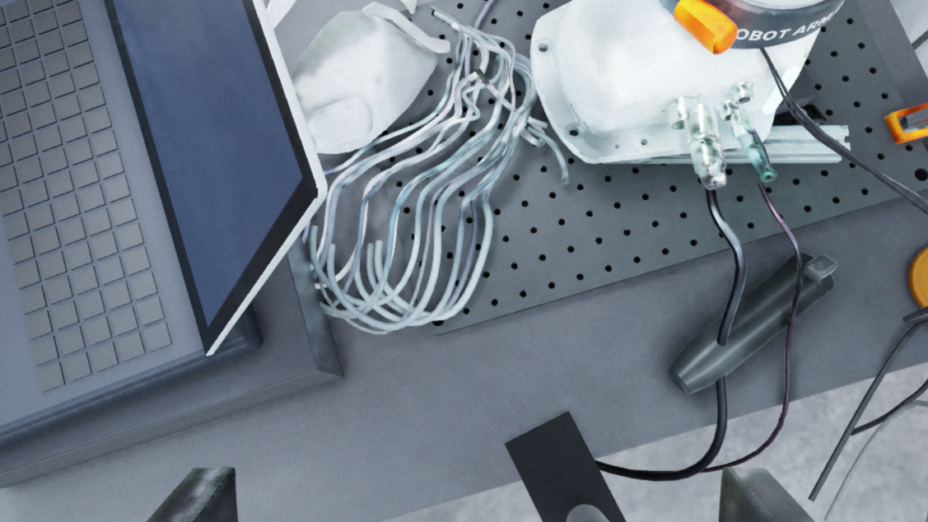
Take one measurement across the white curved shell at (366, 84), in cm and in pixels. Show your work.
Physical size ≈ 9.6 cm
Opposite edges: (310, 43), (403, 112)
Size in the image = sqrt((403 - 310)^2 + (112 - 43)^2) = 116 px
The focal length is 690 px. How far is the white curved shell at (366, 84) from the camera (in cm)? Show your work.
Distance = focal length * physical size / size in the image = 690 * 9.6 / 116 = 57.1 cm
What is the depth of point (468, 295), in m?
0.580
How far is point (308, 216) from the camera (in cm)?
29.4
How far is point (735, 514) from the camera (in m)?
0.110
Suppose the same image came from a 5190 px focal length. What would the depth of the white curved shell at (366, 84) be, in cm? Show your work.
Distance = focal length * physical size / size in the image = 5190 * 9.6 / 116 = 429.5 cm
